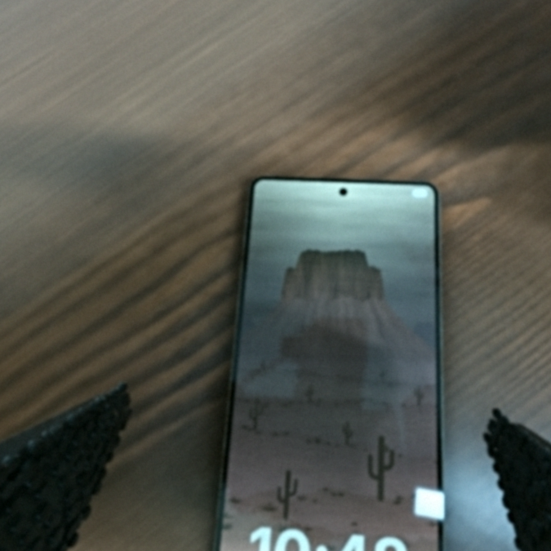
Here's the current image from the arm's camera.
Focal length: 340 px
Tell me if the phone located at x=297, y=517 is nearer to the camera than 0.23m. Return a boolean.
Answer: True
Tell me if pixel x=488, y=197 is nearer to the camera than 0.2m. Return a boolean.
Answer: True
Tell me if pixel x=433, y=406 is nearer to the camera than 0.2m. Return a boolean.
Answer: True
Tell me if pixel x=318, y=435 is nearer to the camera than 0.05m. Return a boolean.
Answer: False
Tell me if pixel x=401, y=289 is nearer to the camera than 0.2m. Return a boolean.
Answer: True
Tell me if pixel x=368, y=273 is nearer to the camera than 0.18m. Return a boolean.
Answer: True
